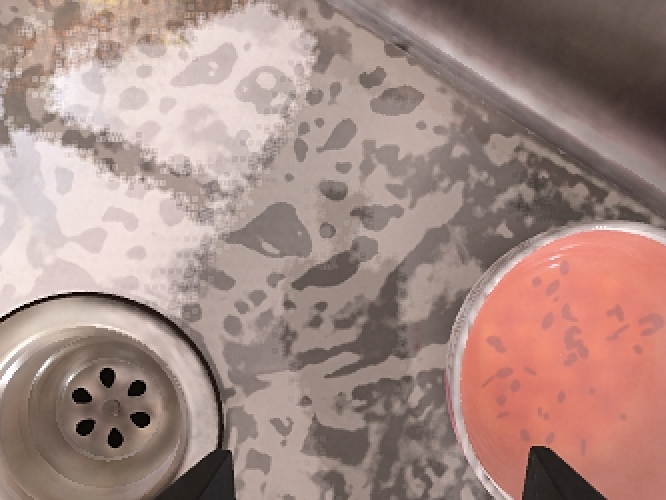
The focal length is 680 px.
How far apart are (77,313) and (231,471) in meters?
0.207

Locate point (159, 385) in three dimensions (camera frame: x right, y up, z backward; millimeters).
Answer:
(-82, -64, -331)

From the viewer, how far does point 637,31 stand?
19.4 centimetres

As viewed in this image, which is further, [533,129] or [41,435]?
[41,435]

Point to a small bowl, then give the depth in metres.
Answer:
(649,345), 0.279 metres

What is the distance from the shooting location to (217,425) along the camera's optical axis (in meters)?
0.297

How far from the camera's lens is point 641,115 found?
243mm

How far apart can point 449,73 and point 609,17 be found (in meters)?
0.098

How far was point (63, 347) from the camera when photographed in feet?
1.073

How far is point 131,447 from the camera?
335 millimetres

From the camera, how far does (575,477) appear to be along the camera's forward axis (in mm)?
92

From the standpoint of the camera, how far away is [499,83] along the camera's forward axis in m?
0.285

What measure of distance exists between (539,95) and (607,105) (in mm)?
35

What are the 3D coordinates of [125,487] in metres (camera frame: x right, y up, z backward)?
(-0.097, -0.111, -0.328)

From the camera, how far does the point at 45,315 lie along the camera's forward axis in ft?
0.969

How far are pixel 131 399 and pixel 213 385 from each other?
6.0 centimetres

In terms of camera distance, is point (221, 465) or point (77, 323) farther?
point (77, 323)

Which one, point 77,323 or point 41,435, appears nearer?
point 77,323
